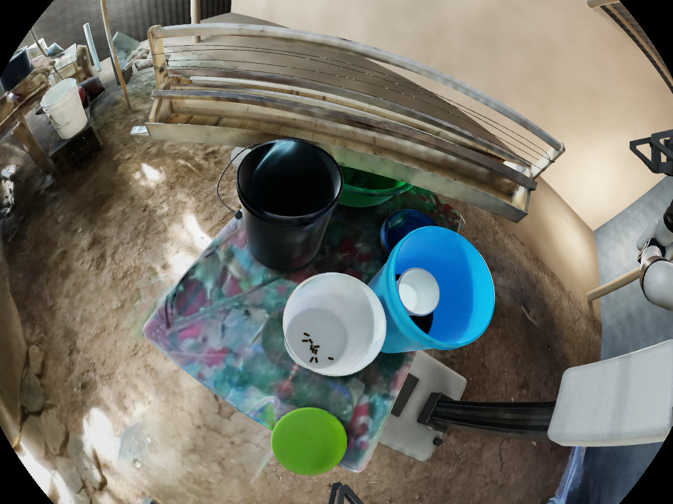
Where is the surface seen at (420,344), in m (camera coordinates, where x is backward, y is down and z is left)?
(-0.332, 0.127, -0.117)

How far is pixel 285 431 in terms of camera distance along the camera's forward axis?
1.221 feet

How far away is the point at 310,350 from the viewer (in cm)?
45.0

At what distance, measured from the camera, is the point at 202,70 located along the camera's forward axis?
430 millimetres

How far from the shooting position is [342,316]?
471 mm

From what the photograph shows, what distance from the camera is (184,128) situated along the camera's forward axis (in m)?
0.445

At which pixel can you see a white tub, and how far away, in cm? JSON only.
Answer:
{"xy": [313, 309], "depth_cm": 48.8}

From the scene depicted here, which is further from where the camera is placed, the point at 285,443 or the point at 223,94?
the point at 223,94

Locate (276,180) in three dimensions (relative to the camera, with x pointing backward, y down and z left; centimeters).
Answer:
(-48.9, -14.1, 11.8)

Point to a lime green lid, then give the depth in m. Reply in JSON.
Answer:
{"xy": [308, 432], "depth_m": 0.379}

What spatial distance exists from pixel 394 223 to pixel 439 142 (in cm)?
22.5

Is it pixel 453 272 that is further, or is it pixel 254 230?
pixel 453 272

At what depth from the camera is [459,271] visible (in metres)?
0.419

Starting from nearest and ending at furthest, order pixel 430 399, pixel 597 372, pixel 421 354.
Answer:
pixel 597 372
pixel 430 399
pixel 421 354

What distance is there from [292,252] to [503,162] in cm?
69.4

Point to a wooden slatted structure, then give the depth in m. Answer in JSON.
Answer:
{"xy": [367, 142], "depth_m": 0.573}

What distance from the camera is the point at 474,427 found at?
645 mm

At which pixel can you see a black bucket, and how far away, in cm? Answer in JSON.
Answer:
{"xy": [276, 212], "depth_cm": 56.2}

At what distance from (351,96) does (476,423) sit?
100.9 centimetres

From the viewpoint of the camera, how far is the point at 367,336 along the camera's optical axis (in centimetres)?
37.8

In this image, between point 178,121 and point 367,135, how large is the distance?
1.497ft
